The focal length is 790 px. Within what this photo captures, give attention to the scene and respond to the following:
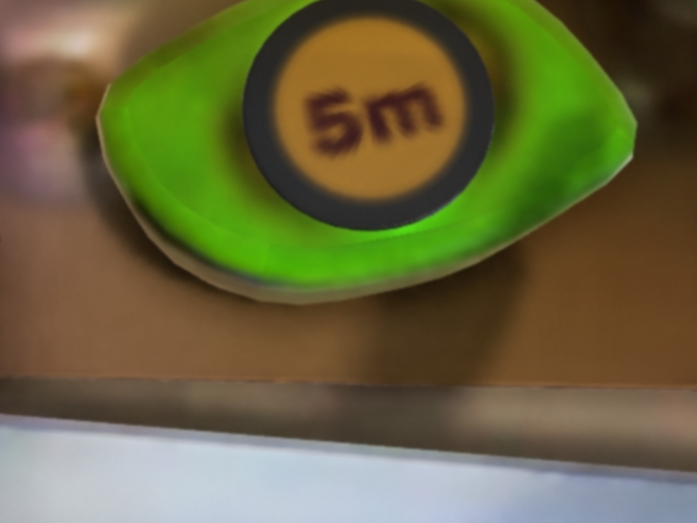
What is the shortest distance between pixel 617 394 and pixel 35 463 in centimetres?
10.0

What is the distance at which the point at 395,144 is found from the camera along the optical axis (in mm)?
109

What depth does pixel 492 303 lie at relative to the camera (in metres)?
0.135

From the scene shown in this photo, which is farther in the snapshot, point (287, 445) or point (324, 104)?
point (324, 104)

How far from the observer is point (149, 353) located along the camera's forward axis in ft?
0.421

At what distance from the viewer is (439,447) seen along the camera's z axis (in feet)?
0.439

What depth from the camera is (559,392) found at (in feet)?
0.450

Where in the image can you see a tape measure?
(341, 109)

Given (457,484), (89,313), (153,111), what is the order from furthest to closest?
1. (89,313)
2. (153,111)
3. (457,484)

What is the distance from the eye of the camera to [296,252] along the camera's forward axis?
4.17 inches

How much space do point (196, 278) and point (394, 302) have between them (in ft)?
0.110

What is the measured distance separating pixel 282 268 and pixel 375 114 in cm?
2.5

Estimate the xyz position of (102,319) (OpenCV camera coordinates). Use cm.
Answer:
(-4.0, 1.0, 12.8)

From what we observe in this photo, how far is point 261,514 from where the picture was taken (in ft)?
0.248

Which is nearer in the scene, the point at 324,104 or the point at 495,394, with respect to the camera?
the point at 324,104

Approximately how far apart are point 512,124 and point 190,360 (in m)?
0.063

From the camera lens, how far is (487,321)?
134mm

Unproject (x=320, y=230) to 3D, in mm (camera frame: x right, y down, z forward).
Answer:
(-4, -4, 106)
